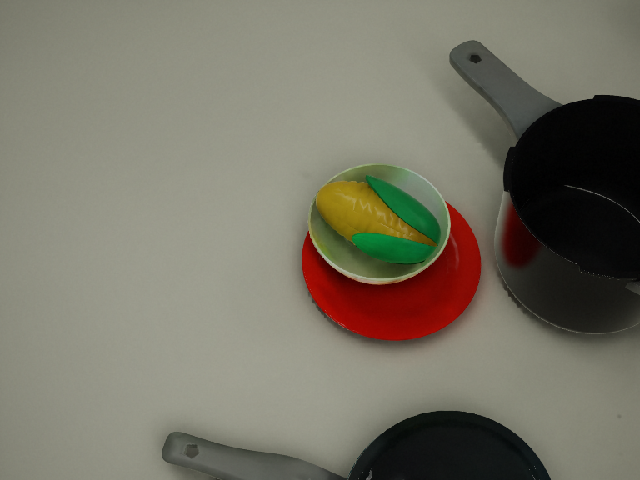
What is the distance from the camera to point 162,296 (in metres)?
0.662

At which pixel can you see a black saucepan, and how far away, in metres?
(563,264), 0.583 metres

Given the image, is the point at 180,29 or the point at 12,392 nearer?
the point at 12,392

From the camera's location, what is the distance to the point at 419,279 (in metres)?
0.666

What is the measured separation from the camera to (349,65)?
0.740 metres

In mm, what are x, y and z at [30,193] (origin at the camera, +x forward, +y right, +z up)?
(694, -178, 29)

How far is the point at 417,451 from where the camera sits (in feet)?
1.908

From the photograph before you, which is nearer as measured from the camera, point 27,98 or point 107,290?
point 107,290

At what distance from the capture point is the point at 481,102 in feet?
2.384

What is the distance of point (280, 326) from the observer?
0.654 meters

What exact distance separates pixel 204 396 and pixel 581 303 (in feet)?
0.703

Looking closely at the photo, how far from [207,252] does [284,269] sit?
0.157ft

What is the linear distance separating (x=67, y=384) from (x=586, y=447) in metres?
0.292

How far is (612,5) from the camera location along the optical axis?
763 mm

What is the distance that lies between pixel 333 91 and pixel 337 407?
215 mm

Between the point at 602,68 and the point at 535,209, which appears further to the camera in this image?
the point at 602,68

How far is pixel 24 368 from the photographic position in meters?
0.641

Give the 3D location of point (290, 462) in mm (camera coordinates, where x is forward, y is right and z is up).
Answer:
(589, -15, -117)
